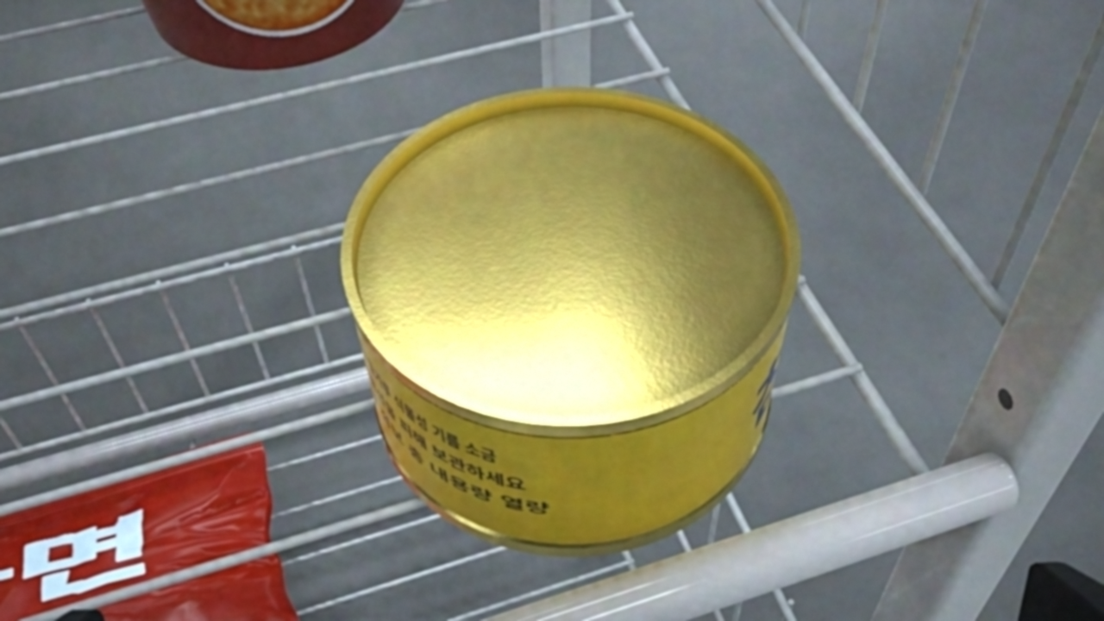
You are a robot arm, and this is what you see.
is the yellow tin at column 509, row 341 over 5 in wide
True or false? False.
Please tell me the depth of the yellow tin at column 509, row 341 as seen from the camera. 7.0 in.
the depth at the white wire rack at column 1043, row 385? 7.1 in.
